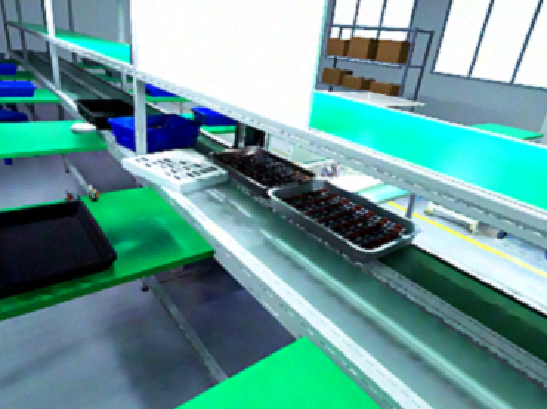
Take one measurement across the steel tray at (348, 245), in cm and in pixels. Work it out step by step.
Actual span ≈ 50.9 cm
Edge pixels: (276, 187), (399, 248)
Span in the image = √((399 - 276)² + (248 - 187)²) = 137 px
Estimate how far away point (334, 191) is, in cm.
152.6
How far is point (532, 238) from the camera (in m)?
0.482
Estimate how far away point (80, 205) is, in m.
1.239
